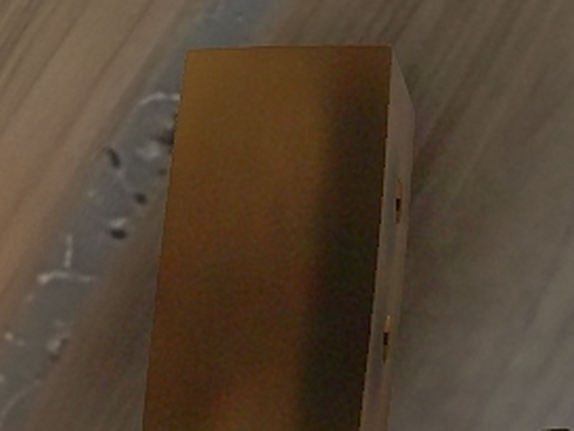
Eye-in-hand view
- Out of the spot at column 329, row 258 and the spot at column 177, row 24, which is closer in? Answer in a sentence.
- The spot at column 329, row 258 is closer to the camera.
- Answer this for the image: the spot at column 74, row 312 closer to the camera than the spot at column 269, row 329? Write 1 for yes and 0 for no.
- 0
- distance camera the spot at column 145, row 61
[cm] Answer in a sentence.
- The spot at column 145, row 61 sits about 17.7cm away.
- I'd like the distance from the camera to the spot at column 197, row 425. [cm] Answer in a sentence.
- It's roughly 11.3cm from the lens.
